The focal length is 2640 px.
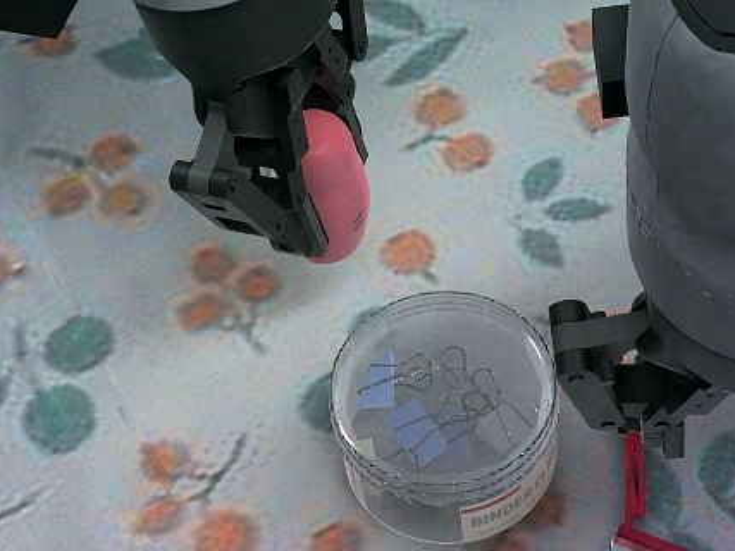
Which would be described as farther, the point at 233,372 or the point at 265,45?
the point at 233,372

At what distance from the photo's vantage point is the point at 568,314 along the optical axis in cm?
82.9

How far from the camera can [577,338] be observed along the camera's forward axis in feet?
2.710

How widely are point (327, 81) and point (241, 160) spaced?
49 mm

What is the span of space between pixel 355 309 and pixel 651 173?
1.596 feet

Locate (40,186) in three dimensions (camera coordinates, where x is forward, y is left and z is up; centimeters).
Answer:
(122.5, 15.2, 4.1)

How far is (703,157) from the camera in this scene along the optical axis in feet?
2.095

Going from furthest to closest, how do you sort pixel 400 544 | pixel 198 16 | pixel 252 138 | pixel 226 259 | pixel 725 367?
pixel 226 259, pixel 400 544, pixel 252 138, pixel 198 16, pixel 725 367

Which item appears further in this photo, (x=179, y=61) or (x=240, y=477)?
(x=240, y=477)

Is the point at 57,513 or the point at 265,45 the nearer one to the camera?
the point at 265,45

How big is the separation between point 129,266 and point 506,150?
0.181m

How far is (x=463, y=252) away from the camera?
46.69 inches

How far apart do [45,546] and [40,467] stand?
0.128 ft

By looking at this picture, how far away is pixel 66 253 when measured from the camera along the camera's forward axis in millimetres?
1203

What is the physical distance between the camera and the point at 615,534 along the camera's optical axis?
1.097m

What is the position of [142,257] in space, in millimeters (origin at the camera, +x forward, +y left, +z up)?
(1198, 102, 8)

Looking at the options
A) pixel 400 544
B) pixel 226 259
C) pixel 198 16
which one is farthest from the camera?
pixel 226 259

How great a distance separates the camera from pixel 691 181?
0.655 metres

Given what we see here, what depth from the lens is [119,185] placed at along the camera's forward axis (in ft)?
4.008

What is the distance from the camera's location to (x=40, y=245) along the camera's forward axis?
1.206 meters

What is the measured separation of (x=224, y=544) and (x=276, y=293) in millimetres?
127

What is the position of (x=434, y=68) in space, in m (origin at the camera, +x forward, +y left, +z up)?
(1.245, -0.032, 0.098)

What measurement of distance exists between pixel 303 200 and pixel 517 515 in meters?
0.166
